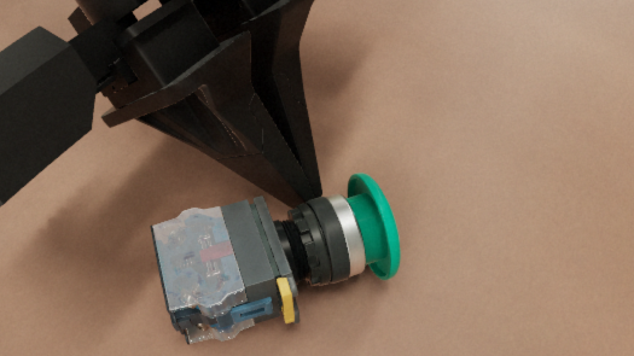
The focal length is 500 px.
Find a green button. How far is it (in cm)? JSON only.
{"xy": [222, 290], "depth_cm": 14.7}
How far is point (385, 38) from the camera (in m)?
0.279
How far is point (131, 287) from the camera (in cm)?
18.2
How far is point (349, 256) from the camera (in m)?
0.157
